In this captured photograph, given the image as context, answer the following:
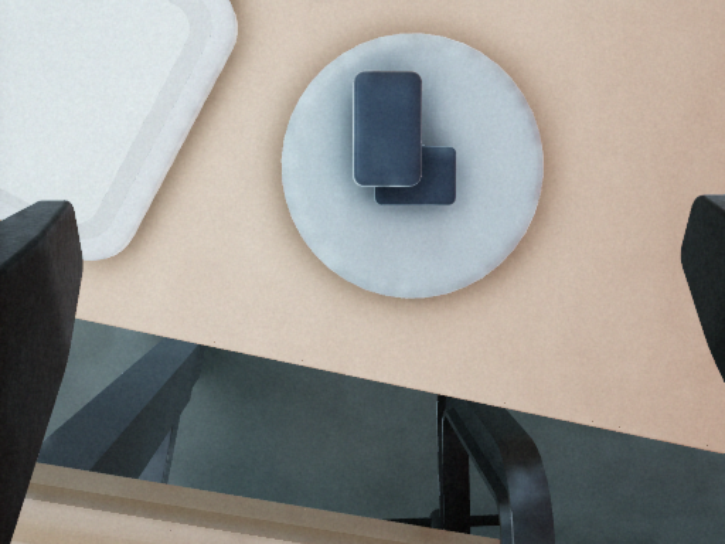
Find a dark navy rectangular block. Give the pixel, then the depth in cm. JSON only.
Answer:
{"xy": [385, 152], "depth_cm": 22.0}

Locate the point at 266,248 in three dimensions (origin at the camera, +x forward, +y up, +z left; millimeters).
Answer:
(244, 7, 28)

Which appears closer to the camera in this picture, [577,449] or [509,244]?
[509,244]

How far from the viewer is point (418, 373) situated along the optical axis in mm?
249

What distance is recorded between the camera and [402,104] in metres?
0.219

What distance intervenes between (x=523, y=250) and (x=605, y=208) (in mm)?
27

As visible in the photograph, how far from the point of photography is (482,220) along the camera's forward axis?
0.770ft

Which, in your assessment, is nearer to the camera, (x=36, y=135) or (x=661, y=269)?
(x=36, y=135)

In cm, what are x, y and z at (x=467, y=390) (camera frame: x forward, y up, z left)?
(25.0, -3.5, -3.1)

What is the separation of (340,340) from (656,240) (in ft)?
0.321

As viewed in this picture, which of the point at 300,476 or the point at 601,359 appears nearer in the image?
the point at 601,359

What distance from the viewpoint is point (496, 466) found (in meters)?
0.285

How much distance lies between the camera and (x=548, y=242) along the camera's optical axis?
24.8 cm

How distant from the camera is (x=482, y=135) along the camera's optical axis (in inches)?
9.17

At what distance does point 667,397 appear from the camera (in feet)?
0.833

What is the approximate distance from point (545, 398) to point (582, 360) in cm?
1.6

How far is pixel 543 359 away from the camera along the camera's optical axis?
251 mm

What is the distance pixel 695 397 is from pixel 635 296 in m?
0.036
